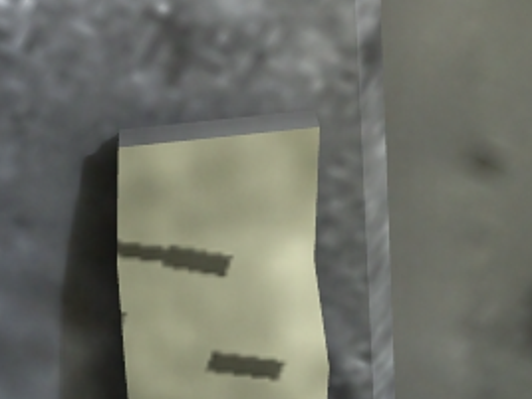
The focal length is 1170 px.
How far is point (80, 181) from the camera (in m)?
0.10
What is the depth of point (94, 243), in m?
0.10
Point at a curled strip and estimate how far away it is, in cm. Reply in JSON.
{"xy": [205, 193], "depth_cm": 9.1}
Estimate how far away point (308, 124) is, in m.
0.09
